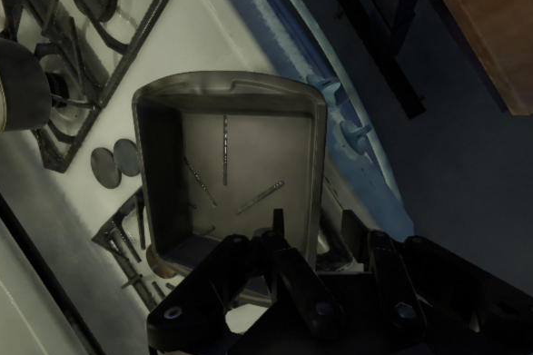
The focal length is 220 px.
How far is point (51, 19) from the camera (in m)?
0.33
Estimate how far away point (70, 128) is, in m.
0.47
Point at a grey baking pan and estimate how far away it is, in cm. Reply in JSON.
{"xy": [190, 110], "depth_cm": 26.5}
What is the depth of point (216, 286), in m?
0.09
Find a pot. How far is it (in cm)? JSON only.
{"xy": [21, 106], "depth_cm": 34.3}
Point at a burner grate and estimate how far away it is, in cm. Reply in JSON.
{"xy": [50, 19], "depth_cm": 33.0}
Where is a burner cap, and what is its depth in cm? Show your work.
Pixel: (107, 179)
Endpoints: (96, 148), (114, 188)
Size in the image = √((114 - 96)² + (188 - 148)²) = 44 px
True size ≈ 7.9 cm
Depth = focal length × true size / size in the image = 220 × 7.9 / 44 = 39.5 cm
